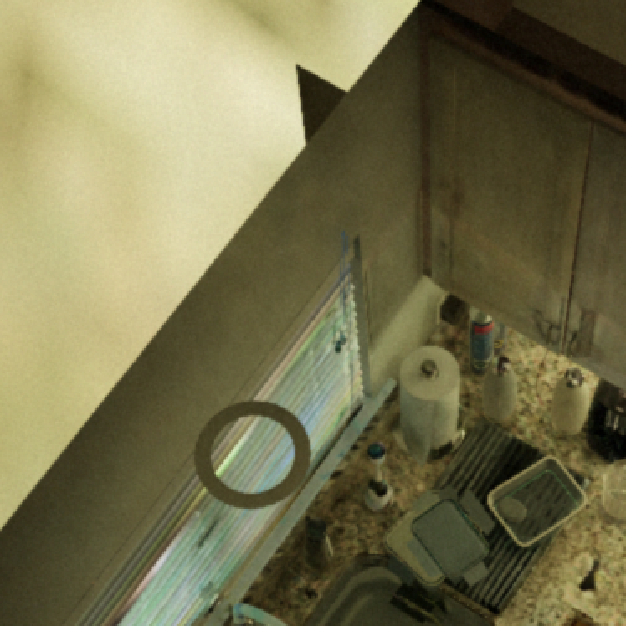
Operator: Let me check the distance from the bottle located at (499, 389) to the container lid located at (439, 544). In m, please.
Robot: 0.39 m.
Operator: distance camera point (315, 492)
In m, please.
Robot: 4.38 m.
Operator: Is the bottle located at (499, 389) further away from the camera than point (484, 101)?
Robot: Yes.
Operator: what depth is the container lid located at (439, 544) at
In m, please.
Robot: 4.48 m.
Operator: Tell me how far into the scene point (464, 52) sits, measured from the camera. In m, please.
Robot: 3.39 m.
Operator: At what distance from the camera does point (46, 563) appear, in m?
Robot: 3.21 m.
